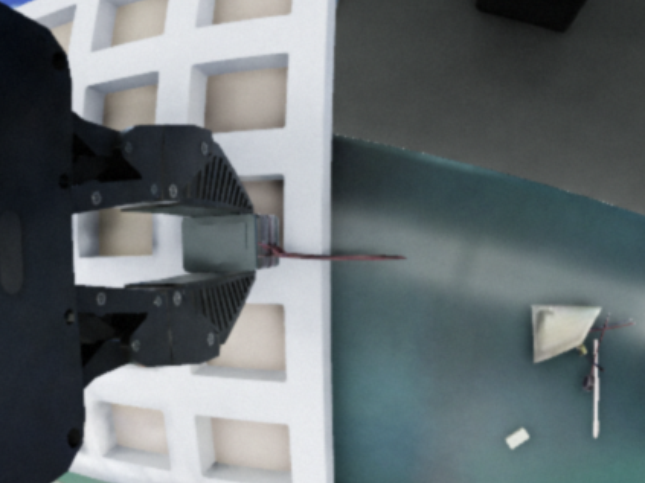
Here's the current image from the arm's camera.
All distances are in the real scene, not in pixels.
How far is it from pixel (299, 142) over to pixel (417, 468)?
approximately 7.8 inches
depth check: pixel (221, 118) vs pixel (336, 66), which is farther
pixel (336, 66)
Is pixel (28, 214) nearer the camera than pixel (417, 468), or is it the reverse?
pixel (28, 214)
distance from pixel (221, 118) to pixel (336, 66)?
approximately 18.2 inches
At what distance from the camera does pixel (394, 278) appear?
approximately 10.1 inches
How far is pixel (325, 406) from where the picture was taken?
approximately 9.7 inches
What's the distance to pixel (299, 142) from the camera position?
approximately 9.5 inches
